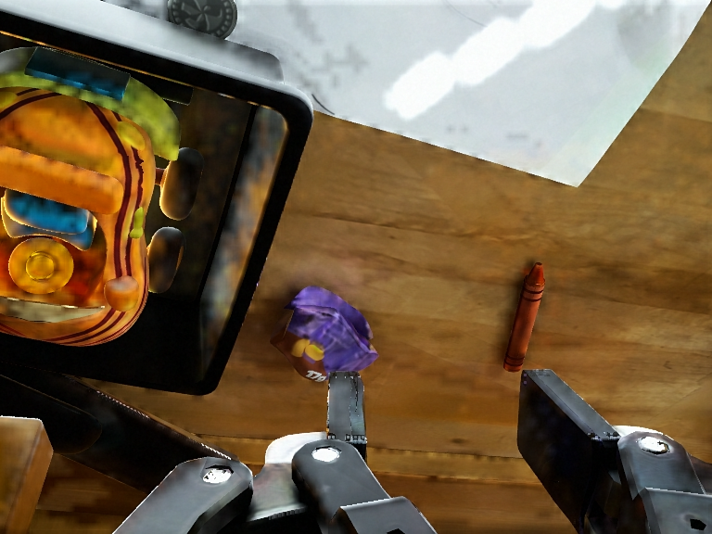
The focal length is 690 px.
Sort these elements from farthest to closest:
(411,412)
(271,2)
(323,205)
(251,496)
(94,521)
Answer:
1. (94,521)
2. (411,412)
3. (323,205)
4. (271,2)
5. (251,496)

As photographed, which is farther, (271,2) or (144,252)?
(144,252)

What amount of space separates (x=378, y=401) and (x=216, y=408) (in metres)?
0.101

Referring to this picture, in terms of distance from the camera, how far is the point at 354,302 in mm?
366

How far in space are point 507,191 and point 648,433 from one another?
20.5cm

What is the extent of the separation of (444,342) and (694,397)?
17.9 cm

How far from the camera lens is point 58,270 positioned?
255mm

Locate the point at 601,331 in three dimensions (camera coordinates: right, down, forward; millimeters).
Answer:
(140, 37, 393)

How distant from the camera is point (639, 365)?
417 millimetres

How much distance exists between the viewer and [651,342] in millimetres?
402

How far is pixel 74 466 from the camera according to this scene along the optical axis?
16.92 inches

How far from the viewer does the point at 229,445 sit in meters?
0.441

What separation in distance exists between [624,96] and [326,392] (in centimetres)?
23.8

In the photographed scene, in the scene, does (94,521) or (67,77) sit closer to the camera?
(67,77)

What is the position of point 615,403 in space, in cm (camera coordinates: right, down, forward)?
(16.7, 8.8, 44.4)

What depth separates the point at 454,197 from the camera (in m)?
0.320

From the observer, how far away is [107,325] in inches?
10.60
